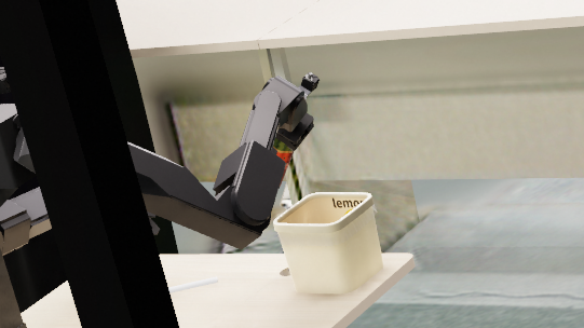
depth of the small cream bin	415 cm.
width of the small cream bin	19 cm.
